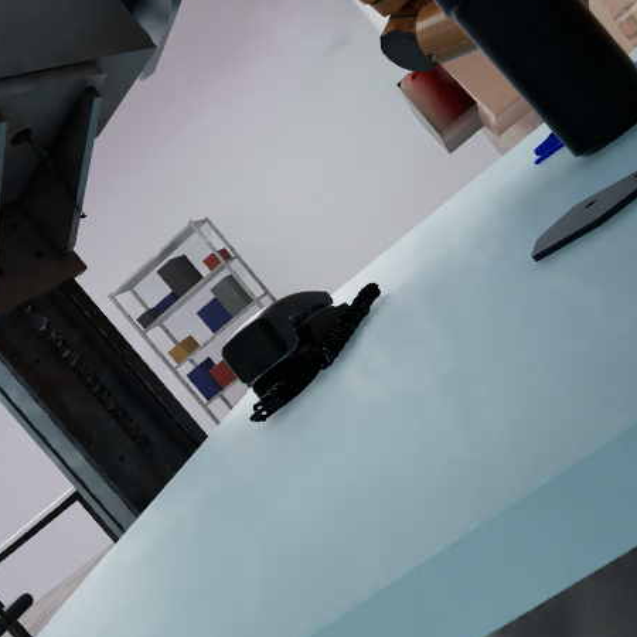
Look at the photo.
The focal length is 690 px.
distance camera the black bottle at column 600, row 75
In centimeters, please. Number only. 47.3
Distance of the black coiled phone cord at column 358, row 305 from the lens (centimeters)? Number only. 64.5
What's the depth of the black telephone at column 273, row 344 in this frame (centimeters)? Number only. 50.6
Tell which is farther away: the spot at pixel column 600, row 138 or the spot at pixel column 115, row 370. spot at pixel column 115, row 370
